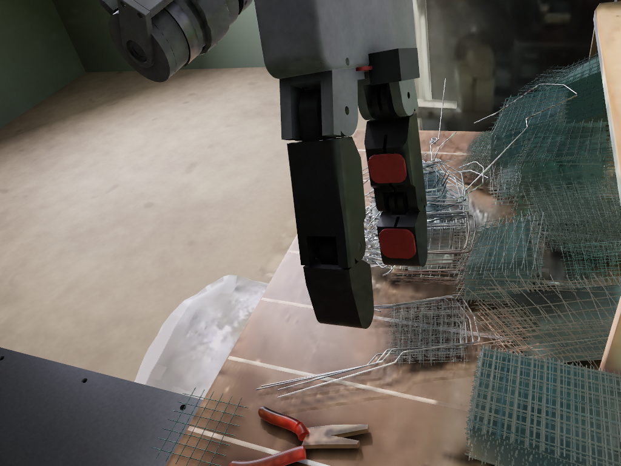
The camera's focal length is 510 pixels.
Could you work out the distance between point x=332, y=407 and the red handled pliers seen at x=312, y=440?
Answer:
They're about 0.044m apart.
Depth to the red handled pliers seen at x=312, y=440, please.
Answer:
Estimated at 0.496m.
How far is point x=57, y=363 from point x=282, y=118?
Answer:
~0.751m
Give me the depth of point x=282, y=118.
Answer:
Its depth is about 0.350m.
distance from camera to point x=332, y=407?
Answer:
About 0.530m from the camera.
